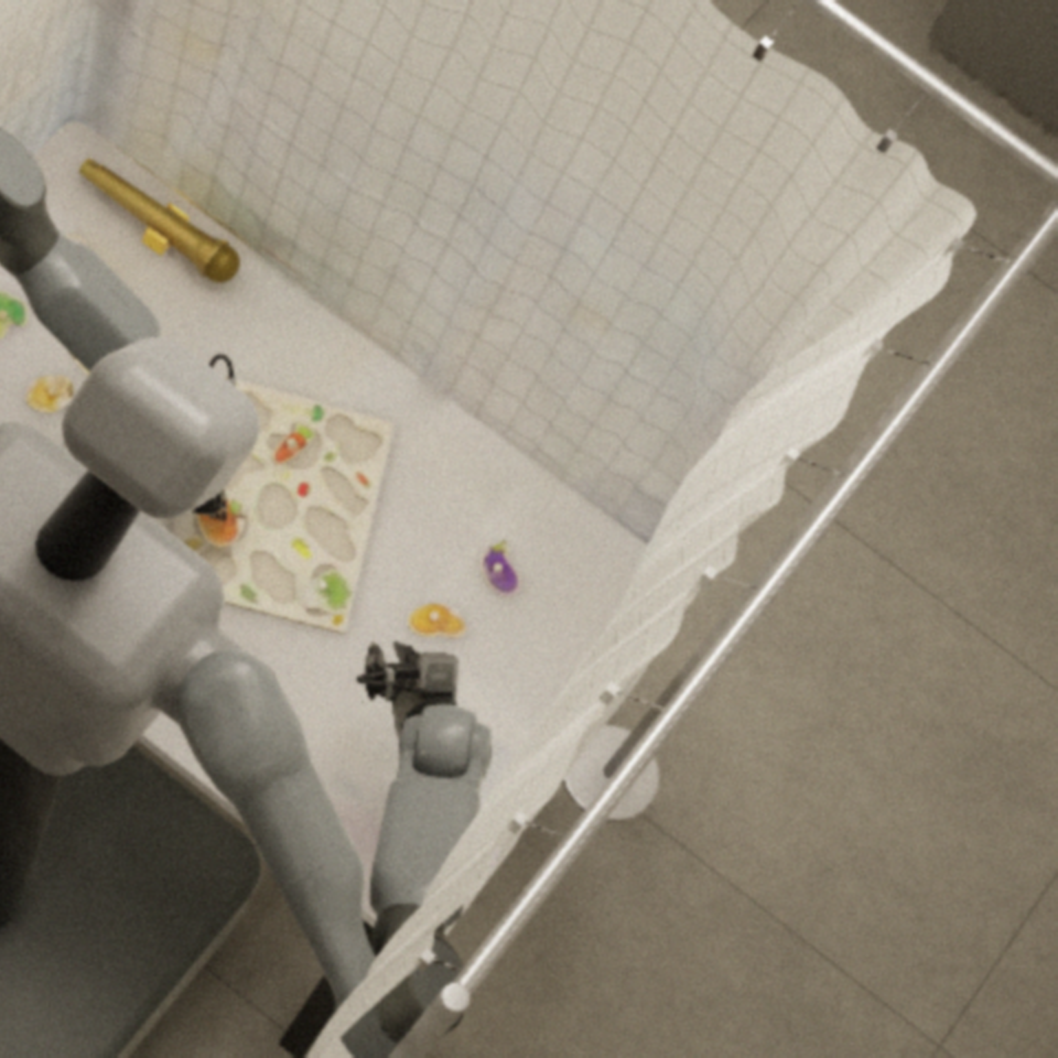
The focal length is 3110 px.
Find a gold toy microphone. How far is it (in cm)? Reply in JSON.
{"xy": [223, 265], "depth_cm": 390.3}
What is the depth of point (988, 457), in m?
4.941
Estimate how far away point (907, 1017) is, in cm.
453.1
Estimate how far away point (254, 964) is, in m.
4.375
